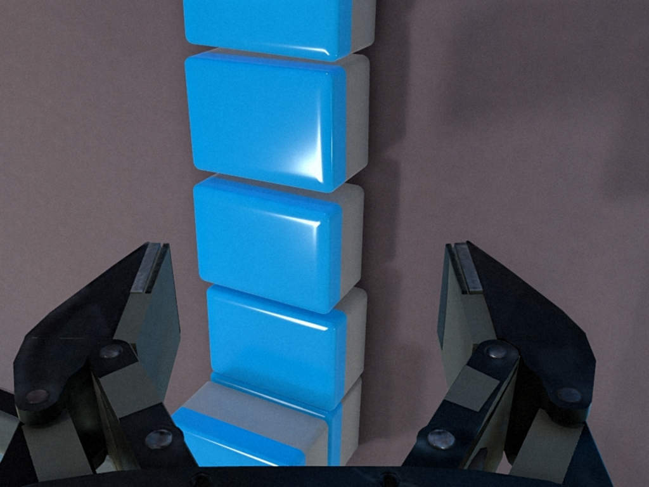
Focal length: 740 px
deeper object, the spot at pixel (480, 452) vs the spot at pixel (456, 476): the spot at pixel (480, 452)
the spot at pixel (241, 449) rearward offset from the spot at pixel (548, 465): 122 millimetres
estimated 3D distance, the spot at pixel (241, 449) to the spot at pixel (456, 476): 158 millimetres
